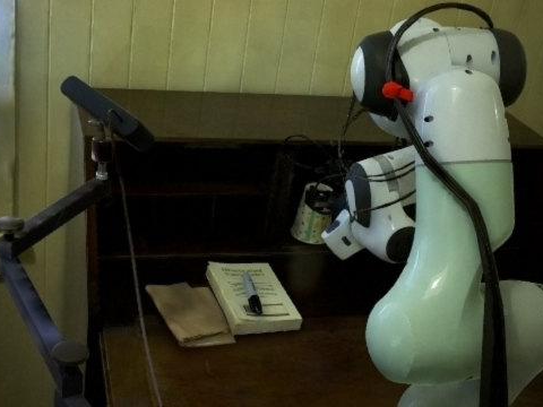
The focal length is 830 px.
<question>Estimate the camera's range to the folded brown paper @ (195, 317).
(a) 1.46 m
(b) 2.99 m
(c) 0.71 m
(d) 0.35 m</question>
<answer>a</answer>
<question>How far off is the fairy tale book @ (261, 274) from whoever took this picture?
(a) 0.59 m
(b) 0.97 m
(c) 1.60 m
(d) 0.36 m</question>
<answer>c</answer>
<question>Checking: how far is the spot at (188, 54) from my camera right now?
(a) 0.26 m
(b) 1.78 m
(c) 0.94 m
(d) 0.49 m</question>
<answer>b</answer>
